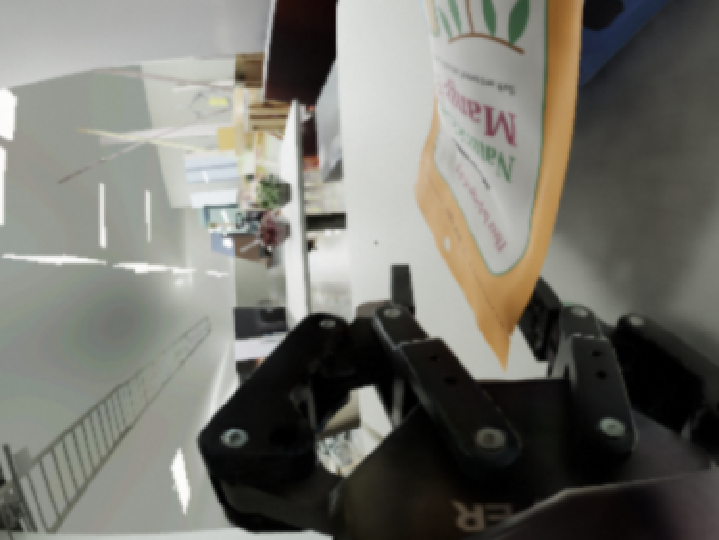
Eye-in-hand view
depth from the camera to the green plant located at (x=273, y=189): 1.472 m.
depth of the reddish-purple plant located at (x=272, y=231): 1.600 m.
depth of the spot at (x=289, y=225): 1.635 m.
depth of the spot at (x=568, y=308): 0.123 m.
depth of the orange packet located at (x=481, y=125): 0.135 m.
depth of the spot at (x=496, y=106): 0.123 m.
